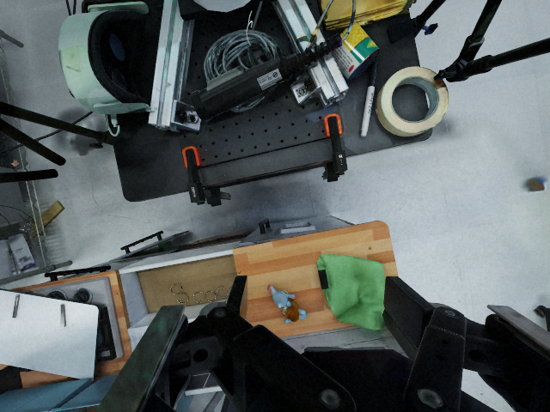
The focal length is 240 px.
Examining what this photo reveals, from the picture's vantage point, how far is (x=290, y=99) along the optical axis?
1.450 ft

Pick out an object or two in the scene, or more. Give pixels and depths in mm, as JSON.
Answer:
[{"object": "green cloth", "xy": [354, 287], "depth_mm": 595}, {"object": "marker", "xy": [372, 86], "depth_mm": 430}, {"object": "masking tape roll", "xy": [396, 123], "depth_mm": 415}, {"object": "headset", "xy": [115, 45], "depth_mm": 420}, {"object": "detached white cabinet door", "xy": [31, 342], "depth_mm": 627}]

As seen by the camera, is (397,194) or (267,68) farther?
(397,194)

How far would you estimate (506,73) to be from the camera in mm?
1097

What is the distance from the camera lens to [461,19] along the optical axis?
43.49 inches

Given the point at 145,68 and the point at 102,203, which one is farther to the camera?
the point at 102,203

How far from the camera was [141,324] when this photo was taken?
26.46 inches

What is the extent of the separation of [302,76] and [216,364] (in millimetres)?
433

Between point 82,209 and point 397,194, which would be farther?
point 82,209

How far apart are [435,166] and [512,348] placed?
1.25m

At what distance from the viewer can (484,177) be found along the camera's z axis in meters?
1.12

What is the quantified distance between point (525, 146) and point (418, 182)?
494mm

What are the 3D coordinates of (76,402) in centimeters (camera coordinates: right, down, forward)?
(-41.6, 41.5, 50.8)

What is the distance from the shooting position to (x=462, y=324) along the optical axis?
0.10 m

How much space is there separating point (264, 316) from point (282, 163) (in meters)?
0.40

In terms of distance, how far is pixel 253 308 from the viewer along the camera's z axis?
0.62 meters

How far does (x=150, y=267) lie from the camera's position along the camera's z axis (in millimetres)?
656

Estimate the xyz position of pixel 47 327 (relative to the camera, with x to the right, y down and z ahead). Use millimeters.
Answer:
(-584, 313, 621)
